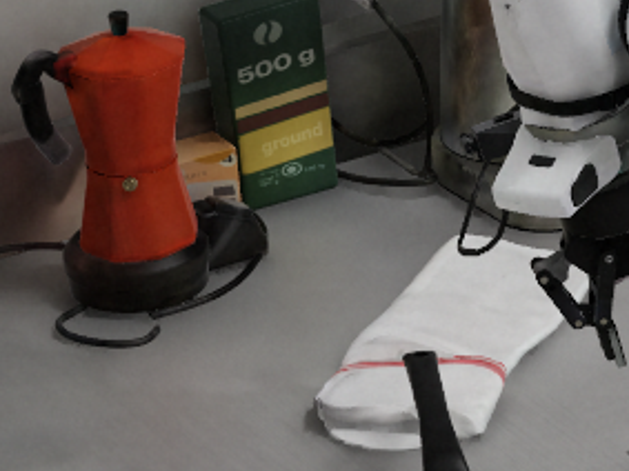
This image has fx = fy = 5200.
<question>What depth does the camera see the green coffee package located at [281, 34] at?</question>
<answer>around 4.50 metres</answer>
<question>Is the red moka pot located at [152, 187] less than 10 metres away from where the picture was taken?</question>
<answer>yes</answer>
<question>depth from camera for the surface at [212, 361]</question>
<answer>around 4.29 metres</answer>
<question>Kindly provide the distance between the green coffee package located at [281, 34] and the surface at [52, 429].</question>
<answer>around 0.49 metres</answer>
